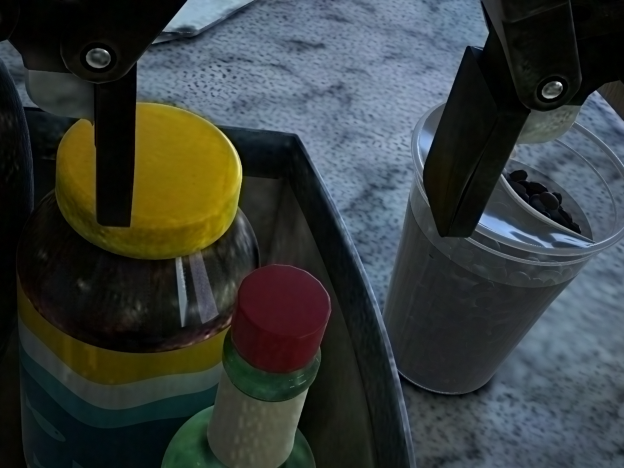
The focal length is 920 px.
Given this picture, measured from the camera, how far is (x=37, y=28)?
15.2cm

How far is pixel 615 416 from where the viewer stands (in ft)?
1.480

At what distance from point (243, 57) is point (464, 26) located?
7.16 inches

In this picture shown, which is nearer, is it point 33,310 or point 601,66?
point 601,66

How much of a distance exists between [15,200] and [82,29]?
0.161 metres

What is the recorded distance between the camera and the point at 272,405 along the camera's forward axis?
0.236 metres

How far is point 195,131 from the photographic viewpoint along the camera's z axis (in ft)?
0.944

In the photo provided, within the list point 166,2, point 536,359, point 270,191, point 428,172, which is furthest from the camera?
point 536,359

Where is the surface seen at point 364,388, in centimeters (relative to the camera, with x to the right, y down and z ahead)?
(1.8, 5.2, 31.3)

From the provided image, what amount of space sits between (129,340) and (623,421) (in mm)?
276

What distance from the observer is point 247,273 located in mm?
298

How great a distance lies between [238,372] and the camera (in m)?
0.230

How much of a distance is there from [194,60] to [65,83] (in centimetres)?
43.6

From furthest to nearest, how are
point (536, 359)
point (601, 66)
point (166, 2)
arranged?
point (536, 359) → point (601, 66) → point (166, 2)

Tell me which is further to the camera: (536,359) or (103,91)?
(536,359)

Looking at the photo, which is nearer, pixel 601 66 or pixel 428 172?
pixel 601 66

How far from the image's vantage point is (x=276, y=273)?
230mm

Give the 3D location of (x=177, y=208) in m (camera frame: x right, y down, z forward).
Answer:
(-0.038, -0.007, 0.263)

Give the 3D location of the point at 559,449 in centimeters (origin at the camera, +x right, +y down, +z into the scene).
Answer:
(11.6, 10.0, 43.1)

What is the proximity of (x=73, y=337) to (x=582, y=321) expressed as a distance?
30.4 cm

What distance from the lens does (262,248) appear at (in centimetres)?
40.8

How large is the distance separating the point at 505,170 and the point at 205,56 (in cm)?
24.5

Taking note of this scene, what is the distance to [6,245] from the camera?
0.971 feet
